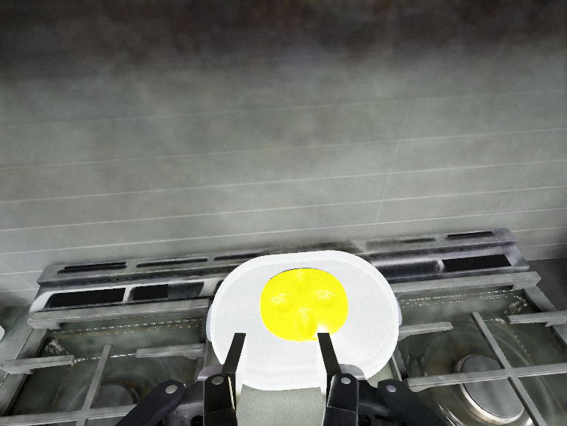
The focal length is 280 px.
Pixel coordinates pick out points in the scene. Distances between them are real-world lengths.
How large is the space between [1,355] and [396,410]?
62.6cm

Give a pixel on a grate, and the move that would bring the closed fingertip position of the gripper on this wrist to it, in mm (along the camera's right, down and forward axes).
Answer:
[548, 315], offset (347, 52, 190)

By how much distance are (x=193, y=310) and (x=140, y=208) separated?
158 millimetres

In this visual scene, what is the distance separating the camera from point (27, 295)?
49.3 cm

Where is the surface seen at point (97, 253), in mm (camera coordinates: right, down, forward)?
(-290, 63, 430)

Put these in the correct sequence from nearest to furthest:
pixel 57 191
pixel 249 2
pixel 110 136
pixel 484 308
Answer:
pixel 249 2 < pixel 110 136 < pixel 57 191 < pixel 484 308

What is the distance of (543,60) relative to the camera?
282mm

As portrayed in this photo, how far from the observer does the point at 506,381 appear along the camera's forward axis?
344 mm

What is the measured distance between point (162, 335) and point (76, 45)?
36.2 centimetres

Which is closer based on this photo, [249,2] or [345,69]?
[249,2]

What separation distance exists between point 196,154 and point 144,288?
0.226 metres

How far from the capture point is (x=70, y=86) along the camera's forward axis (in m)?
0.264

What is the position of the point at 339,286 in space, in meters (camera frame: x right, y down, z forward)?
(0.070, 0.091, 0.343)

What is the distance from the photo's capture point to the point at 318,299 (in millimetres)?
337

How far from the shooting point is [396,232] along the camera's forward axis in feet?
1.490

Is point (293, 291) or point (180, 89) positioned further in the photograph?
point (293, 291)

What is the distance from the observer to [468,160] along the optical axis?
1.193 feet

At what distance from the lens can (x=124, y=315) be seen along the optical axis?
0.382 meters
